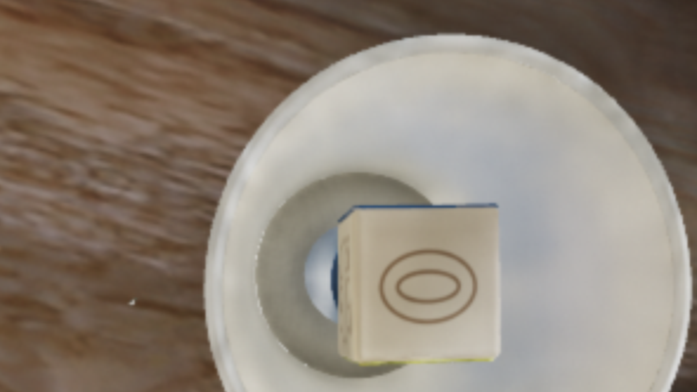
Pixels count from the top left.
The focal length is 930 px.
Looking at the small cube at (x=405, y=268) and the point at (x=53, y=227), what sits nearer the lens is the small cube at (x=405, y=268).
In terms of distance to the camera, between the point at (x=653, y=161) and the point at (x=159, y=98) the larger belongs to the point at (x=159, y=98).
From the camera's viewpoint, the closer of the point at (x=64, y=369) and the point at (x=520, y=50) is the point at (x=520, y=50).
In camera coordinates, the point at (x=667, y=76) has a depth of 29.7 centimetres.
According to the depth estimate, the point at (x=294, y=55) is 27.9 centimetres from the camera.
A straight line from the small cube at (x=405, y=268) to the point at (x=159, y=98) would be 12.1 centimetres long.
